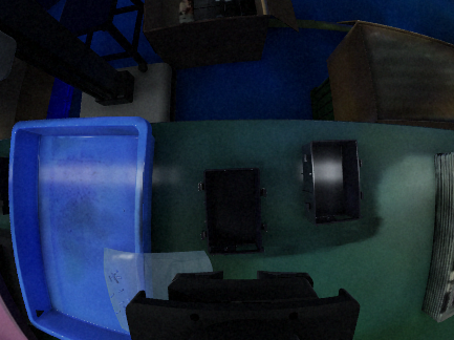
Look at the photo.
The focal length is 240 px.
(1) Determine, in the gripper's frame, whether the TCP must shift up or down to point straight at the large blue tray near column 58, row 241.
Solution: Down.
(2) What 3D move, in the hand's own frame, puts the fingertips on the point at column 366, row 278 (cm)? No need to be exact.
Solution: 25 centimeters to the right, 12 centimeters down and 20 centimeters forward.
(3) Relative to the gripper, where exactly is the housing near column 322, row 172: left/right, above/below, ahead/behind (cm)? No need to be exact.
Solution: 14 centimeters to the right, 9 centimeters up and 20 centimeters forward.
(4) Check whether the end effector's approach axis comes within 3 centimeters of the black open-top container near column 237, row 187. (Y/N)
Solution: N.
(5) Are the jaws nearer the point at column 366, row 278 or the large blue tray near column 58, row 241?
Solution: The point at column 366, row 278.
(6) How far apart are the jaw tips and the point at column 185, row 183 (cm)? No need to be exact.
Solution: 23 centimeters.
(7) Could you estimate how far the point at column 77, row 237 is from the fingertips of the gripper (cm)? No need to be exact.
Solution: 37 centimeters.
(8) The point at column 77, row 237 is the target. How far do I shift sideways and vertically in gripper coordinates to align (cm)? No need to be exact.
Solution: 31 centimeters to the left and 4 centimeters down.
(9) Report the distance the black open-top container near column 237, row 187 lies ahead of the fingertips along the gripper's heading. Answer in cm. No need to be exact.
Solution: 20 centimeters.
